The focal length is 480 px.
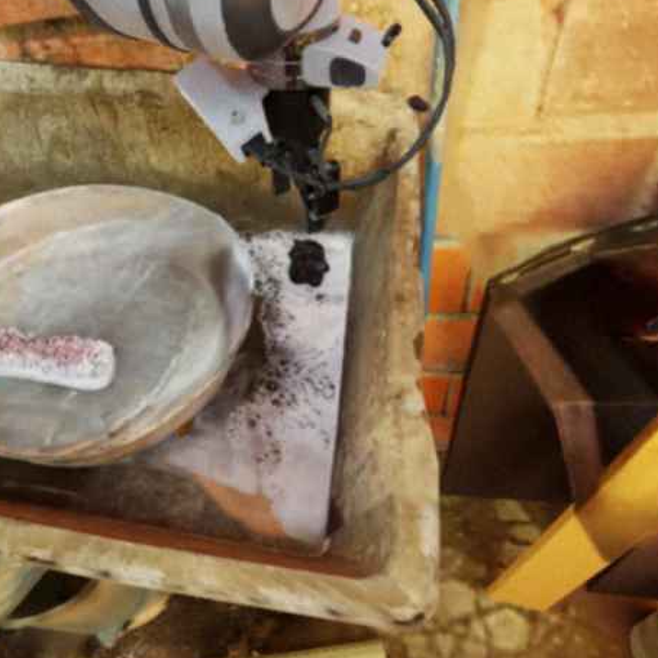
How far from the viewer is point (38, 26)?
603mm

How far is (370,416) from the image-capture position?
39.0cm

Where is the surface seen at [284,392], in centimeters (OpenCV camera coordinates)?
(-5.5, 7.4, 54.8)

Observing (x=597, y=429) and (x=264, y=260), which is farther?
(x=597, y=429)

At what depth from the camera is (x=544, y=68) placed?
2.008ft

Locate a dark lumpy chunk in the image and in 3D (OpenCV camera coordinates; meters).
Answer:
(312,251), at (-0.029, -0.102, 0.656)

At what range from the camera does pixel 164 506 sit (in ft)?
1.478

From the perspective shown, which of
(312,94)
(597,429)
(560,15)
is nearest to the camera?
(312,94)

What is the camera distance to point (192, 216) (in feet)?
2.019

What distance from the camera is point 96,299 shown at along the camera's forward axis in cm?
58.8

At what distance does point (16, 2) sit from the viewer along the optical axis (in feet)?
1.911

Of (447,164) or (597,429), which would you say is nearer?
(447,164)

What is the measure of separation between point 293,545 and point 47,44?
2.259 feet

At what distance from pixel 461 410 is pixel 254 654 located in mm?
685

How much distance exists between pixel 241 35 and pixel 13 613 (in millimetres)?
1110

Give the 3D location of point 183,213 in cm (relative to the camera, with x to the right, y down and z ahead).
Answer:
(-19.4, -14.8, 61.8)

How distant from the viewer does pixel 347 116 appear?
2.090 ft

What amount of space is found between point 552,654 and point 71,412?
1.043m

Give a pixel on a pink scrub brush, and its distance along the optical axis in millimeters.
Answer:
[90, 357], 493 millimeters

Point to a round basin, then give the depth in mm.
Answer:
(126, 258), 640 mm
